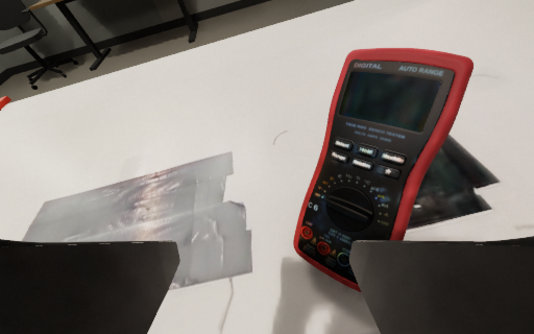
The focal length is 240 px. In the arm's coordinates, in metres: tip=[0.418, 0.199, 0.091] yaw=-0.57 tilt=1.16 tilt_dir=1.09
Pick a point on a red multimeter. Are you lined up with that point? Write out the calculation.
Red multimeter: pixel (399, 133)
Going straight down, the gripper lands at: (299, 309)
Error right in the picture ≈ 0.087 m
Error up in the picture ≈ 0.079 m
Picture right, in the arm's axes = (cos(yaw), sin(yaw)) = (cos(-0.57), sin(-0.57)) = (0.842, -0.540)
Picture up, in the arm's axes = (-sin(yaw), cos(yaw)) = (0.540, 0.842)
Move = error right * picture right + error up * picture up = 0.087 * (0.842, -0.540) + 0.079 * (0.540, 0.842) = (0.116, 0.020) m
New position = tip + move = (0.418, 0.199) + (0.116, 0.020) = (0.534, 0.219) m
Length of the move = sqrt(0.116^2 + 0.020^2) = 0.118 m
Lined up (within 0.02 m)? 0.118 >= 0.02, so no
